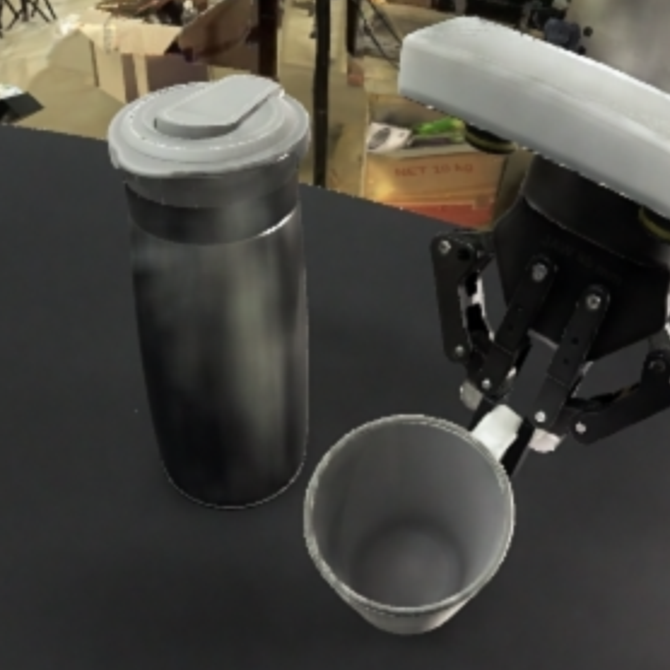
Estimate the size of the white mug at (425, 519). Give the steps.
Actual span ≈ 8.3 cm
Opposite edges: (303, 519), (513, 519)
Apparent span = 513 - 303 = 210 px
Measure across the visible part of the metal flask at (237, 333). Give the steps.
Actual span ≈ 8.5 cm
Opposite edges: (140, 342), (308, 327)
Apparent span = √((308 - 140)² + (342 - 327)²) = 169 px
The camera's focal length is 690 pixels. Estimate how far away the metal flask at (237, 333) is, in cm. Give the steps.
Distance = focal length × actual span / apparent span = 690 × 8.5 / 169 = 34.7 cm
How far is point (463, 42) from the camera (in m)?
0.180
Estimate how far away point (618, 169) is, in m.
0.162
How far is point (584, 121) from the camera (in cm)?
16.1
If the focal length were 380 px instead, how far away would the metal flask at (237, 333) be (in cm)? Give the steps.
Distance = focal length × actual span / apparent span = 380 × 8.5 / 169 = 19.1 cm
